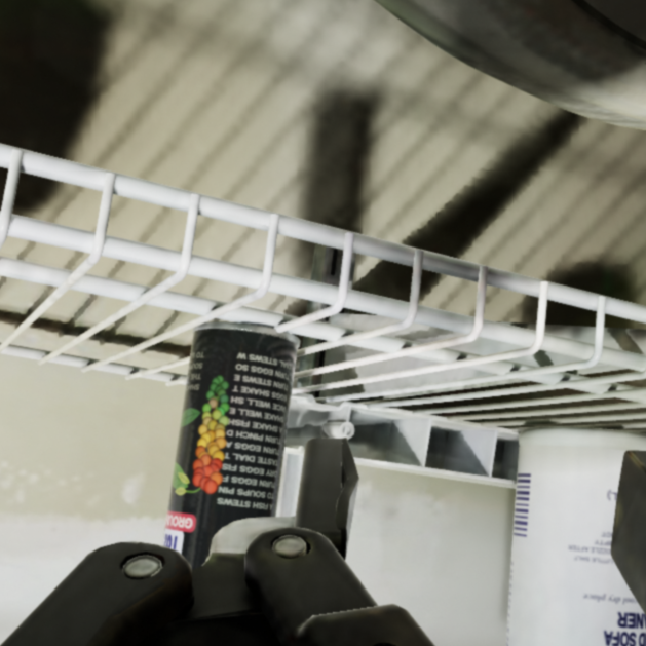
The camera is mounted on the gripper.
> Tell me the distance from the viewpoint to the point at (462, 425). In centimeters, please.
57.3
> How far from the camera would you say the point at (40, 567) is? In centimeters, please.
55.6
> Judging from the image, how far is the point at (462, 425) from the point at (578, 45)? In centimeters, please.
24.3
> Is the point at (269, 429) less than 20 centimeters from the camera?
No
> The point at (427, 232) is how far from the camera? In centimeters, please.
69.5
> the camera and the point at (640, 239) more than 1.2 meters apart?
No
